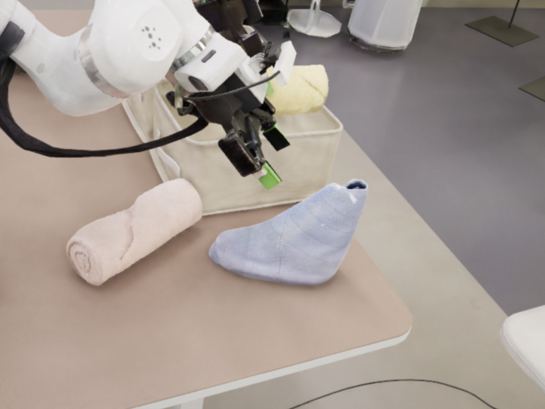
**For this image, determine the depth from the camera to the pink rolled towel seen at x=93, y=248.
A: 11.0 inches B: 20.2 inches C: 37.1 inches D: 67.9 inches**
C

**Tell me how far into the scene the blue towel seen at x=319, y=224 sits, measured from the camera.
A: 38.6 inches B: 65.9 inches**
A

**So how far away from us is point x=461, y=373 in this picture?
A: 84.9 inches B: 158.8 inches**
A

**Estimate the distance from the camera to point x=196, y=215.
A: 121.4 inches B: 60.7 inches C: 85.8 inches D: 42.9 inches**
D

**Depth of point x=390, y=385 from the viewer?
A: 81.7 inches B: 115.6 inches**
A

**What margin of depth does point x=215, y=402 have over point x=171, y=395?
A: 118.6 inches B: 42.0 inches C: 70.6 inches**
B

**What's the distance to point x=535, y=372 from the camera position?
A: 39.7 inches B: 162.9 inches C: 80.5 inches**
A

